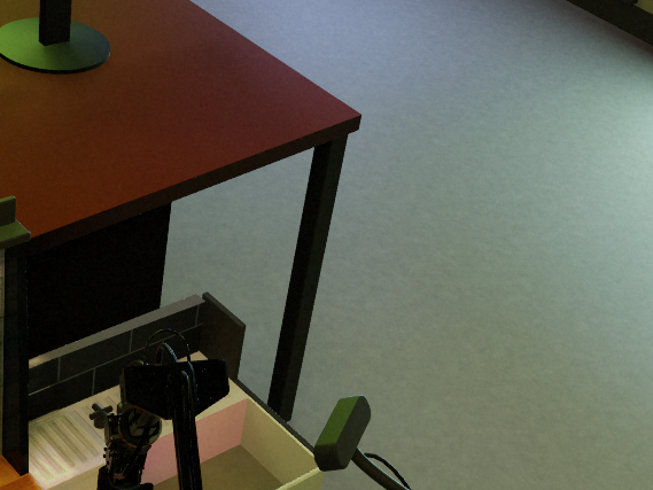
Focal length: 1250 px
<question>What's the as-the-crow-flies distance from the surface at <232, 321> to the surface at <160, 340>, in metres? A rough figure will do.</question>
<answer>0.1</answer>
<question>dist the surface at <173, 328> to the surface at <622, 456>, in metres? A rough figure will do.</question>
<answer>1.2</answer>
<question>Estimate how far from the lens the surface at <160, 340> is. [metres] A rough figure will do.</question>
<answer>1.8</answer>
